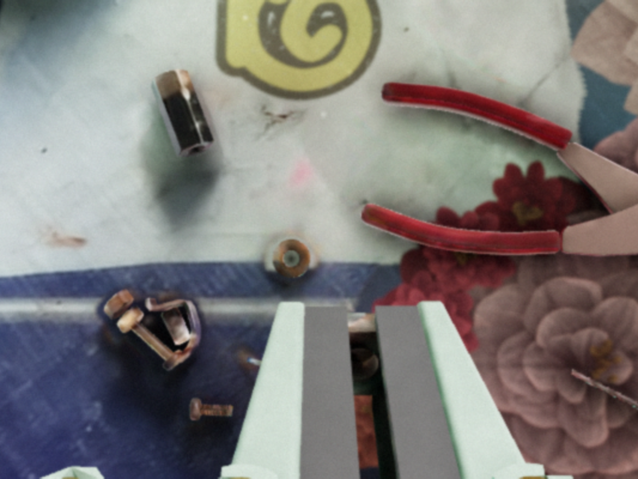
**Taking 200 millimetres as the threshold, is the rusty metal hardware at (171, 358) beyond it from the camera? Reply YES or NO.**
YES

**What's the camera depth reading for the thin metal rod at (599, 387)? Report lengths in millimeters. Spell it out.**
two hundred eighty-eight millimetres

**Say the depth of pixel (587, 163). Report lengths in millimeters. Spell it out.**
two hundred ninety-two millimetres

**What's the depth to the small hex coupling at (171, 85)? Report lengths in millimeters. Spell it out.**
three hundred eight millimetres

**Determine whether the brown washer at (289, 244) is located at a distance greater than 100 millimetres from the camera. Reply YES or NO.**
YES

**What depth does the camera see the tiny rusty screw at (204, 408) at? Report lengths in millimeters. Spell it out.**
three hundred four millimetres

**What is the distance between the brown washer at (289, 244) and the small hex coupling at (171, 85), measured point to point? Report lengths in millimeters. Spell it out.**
seventy-six millimetres

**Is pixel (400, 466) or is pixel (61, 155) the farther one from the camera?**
pixel (61, 155)

